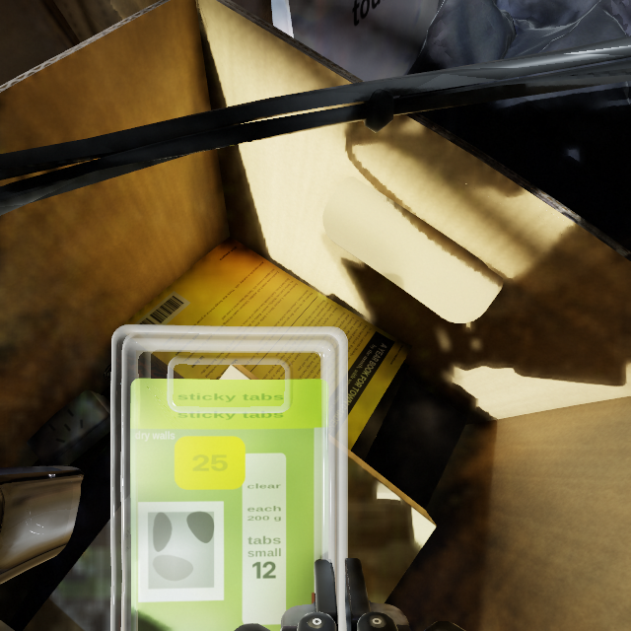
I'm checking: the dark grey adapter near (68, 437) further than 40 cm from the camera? No.
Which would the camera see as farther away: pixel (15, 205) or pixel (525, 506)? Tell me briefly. Pixel (525, 506) is more distant.
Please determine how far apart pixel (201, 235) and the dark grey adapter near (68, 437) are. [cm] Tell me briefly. Estimated: 19.2 cm.
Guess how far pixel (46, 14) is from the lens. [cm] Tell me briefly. The camera is 18.4 cm from pixel (46, 14).
